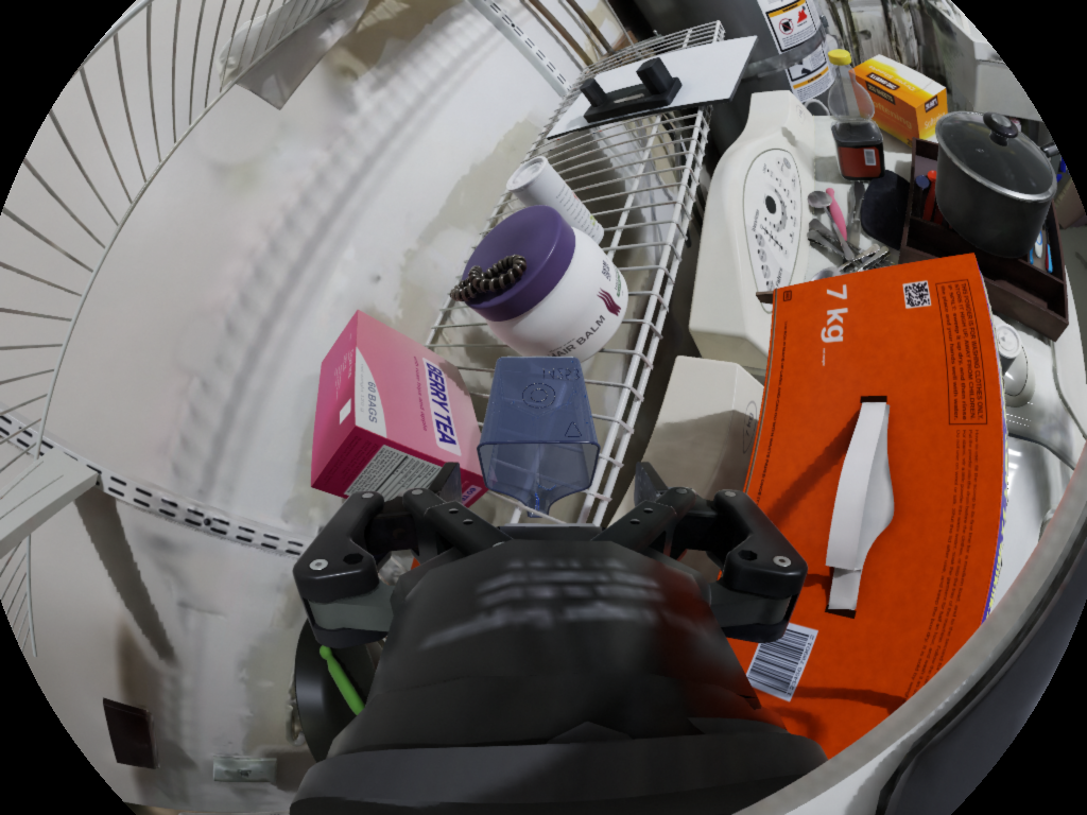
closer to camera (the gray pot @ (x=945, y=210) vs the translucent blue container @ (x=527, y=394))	translucent blue container
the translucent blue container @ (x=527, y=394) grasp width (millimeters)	61
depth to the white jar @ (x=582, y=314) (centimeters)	25.4
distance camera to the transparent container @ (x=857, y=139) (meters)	0.400
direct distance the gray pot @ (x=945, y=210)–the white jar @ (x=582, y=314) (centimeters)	57.4
